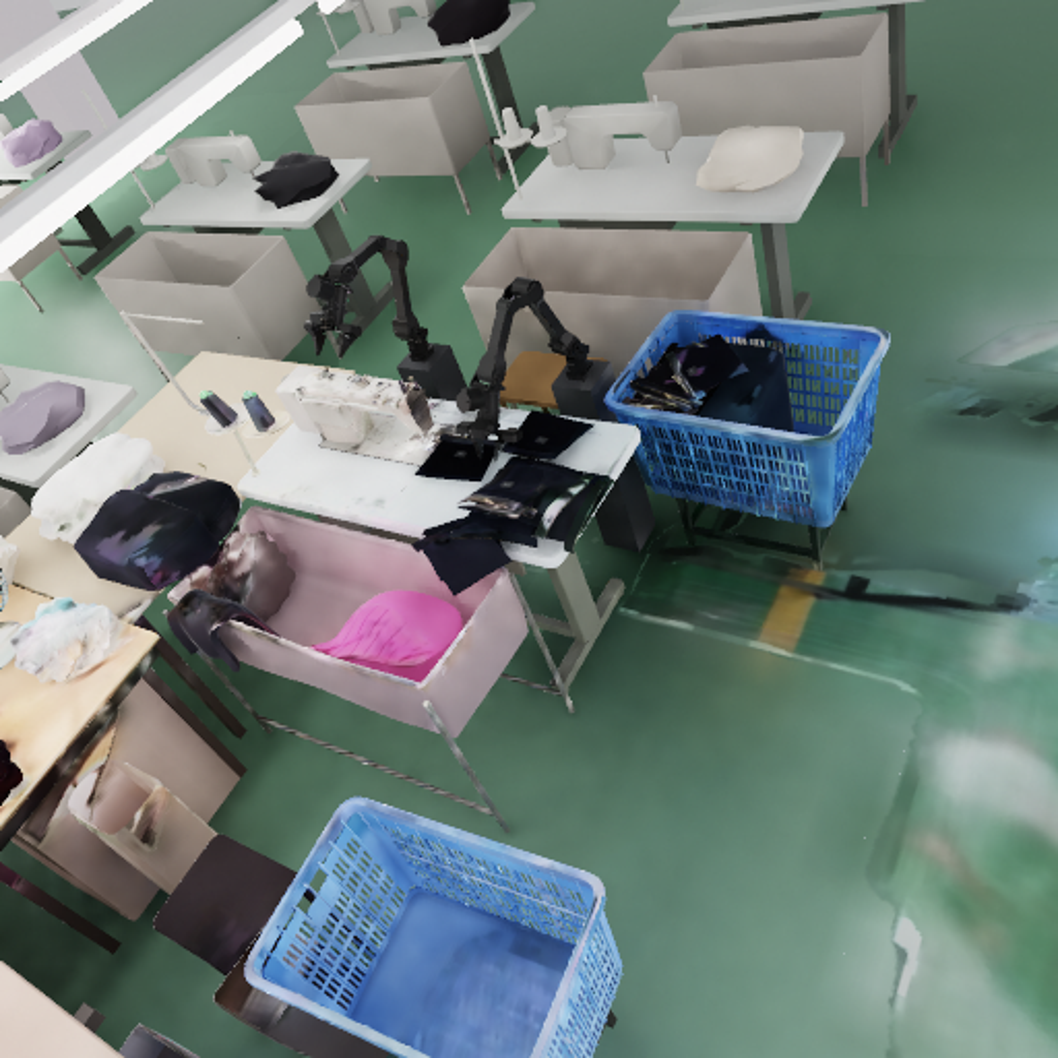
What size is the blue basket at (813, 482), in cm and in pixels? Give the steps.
True size ≈ 77.7 cm
Edges: (613, 386), (871, 432)
Size in pixels = √((871 - 613)² + (432 - 386)²) = 262 px
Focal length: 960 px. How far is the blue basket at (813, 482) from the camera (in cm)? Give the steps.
Distance = focal length × true size / size in pixels = 960 × 77.7 / 262 = 284.7 cm
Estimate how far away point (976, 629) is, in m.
2.791
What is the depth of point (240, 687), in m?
3.497
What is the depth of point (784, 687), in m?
2.847
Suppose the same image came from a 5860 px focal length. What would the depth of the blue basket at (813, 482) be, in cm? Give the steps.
Distance = focal length × true size / size in pixels = 5860 × 77.7 / 262 = 1737.9 cm
